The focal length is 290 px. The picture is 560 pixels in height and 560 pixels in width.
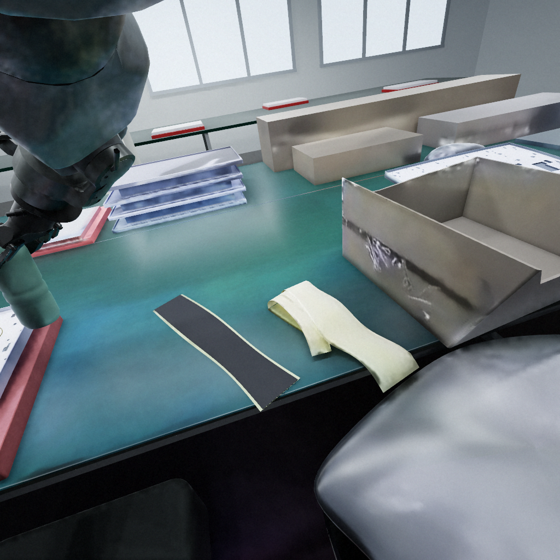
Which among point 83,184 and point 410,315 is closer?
point 83,184

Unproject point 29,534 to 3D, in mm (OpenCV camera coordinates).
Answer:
(-690, 699, 807)

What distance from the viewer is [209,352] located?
590 millimetres

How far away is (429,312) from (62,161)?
0.569m

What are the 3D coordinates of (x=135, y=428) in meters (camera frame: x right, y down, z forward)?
(-0.237, 0.244, 0.481)

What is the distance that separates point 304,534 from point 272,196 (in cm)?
122.4

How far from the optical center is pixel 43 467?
449mm

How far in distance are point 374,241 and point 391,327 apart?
0.189 metres

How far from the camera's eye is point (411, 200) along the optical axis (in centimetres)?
79.8

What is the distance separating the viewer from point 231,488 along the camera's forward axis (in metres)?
1.066

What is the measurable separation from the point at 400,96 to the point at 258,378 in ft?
5.459

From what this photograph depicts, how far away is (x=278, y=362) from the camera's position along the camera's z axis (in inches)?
21.66

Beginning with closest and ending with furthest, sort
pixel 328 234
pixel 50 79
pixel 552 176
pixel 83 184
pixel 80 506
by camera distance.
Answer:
1. pixel 50 79
2. pixel 83 184
3. pixel 552 176
4. pixel 328 234
5. pixel 80 506

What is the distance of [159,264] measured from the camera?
91.6 centimetres

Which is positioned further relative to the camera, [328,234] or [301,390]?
[328,234]

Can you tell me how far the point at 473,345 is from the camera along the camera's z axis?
552mm

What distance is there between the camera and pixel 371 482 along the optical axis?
1.407 ft
